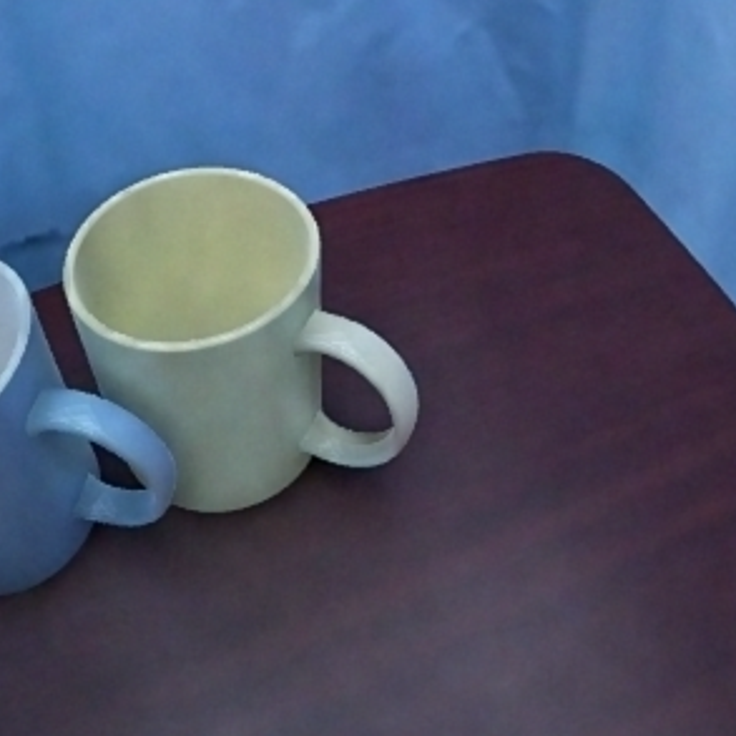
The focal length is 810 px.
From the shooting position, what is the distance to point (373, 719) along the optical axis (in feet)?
0.83

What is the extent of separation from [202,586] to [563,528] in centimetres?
13.8

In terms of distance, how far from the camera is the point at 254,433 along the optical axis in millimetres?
267

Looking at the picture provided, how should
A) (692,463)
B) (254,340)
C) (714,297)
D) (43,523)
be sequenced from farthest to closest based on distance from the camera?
(714,297)
(692,463)
(43,523)
(254,340)

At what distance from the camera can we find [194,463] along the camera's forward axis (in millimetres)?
271

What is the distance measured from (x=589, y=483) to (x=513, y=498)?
0.107 feet

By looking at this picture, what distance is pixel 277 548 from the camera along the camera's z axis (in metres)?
0.29

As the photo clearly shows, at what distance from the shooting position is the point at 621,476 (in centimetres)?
31.6

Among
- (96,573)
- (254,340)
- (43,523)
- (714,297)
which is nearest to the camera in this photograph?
(254,340)

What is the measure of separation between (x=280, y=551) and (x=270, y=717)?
62 millimetres

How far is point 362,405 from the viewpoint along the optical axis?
333 mm

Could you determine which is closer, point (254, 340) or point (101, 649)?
point (254, 340)

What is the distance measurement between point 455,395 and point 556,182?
0.16 m

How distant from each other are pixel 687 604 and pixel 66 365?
0.905 feet

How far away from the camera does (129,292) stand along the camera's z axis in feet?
0.96

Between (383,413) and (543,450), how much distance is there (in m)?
0.07

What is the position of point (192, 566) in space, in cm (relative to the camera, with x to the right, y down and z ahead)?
(-6.6, 7.1, 28.7)

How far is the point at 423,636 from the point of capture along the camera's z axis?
0.27 metres

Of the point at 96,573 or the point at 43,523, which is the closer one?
the point at 43,523

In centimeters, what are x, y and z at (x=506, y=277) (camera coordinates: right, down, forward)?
(6.5, -4.4, 38.2)

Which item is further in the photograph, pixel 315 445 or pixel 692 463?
pixel 692 463

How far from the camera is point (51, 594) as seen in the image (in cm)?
27.8

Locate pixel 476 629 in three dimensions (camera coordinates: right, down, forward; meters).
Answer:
(0.037, 0.092, 0.275)
